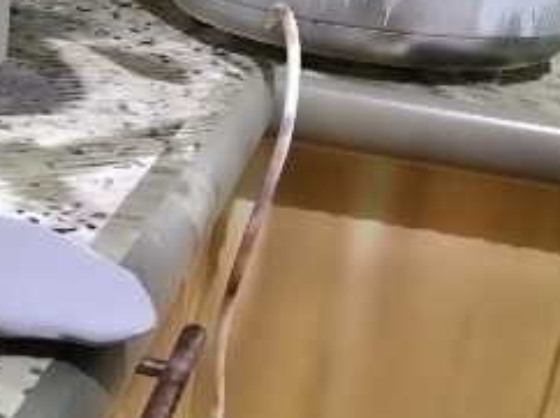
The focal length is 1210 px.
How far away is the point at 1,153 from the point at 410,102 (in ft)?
0.87

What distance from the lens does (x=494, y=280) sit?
0.73 metres

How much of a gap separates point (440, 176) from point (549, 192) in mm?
62

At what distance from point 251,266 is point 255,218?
0.10 metres

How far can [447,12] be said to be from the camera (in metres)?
0.68

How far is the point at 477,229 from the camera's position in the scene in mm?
721

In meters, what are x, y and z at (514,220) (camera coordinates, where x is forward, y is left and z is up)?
(0.716, -0.137, -0.007)

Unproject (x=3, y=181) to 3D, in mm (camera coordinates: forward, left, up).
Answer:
(458, 106, 11)

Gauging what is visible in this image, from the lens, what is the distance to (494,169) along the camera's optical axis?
0.68 m

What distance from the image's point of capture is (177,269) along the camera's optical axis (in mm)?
438

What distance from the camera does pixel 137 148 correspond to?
519 mm

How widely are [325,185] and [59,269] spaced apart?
1.295 feet

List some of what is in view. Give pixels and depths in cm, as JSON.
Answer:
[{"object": "pale lavender-grey slab", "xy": [52, 299], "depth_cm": 32.8}]

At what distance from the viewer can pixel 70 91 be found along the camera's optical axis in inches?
23.25

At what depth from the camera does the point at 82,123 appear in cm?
54.3
